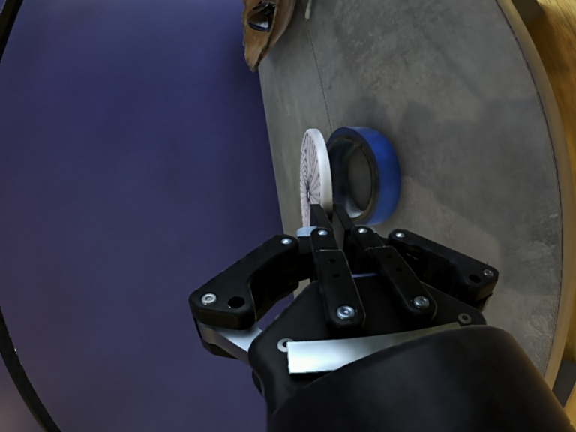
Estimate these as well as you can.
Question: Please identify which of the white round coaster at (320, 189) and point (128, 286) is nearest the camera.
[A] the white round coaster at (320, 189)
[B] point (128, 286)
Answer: A

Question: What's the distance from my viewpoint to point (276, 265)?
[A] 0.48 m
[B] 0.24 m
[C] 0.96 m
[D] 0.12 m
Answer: D

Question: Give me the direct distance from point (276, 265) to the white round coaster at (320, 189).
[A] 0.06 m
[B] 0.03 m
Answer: A

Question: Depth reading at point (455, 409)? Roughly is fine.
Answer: 0.03 m.

